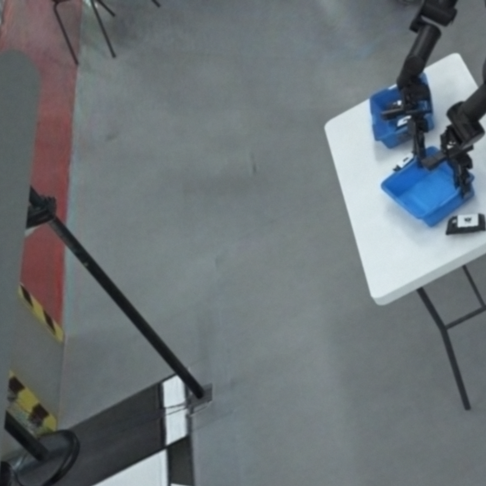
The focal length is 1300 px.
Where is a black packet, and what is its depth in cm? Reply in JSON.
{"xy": [468, 221], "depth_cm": 418.3}
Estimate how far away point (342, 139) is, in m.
5.001
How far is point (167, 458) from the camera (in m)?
5.381
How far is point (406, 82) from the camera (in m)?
4.502
